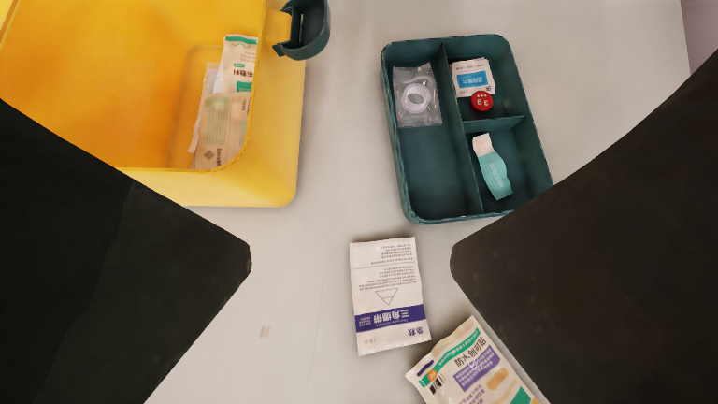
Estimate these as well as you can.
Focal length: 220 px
Give the horizontal offset in the image from the fingertips to the clear plastic bag at x=426, y=108.
A: left 3.2in
B: right 3.2in
B
Give the horizontal offset in the image from the fingertips to the small teal white packet at x=495, y=165.
A: right 6.2in
B: left 6.2in
A
Give the horizontal offset in the image from the fingertips to point x=425, y=168.
A: left 3.1in
B: right 3.1in
B
Give the horizontal offset in the image from the fingertips to point x=511, y=188.
A: left 7.0in
B: right 7.0in
B
From the wrist cam's point of view, where is point x=357, y=64 relative to the gripper's aim, horizontally and vertically?
A: right 0.0in; down 5.0in
B: right 0.0in; up 5.0in
B
Is the gripper going to be short of the small teal white packet at x=495, y=165 even after moving 4in in the direction it points?
A: No
B: Yes
B
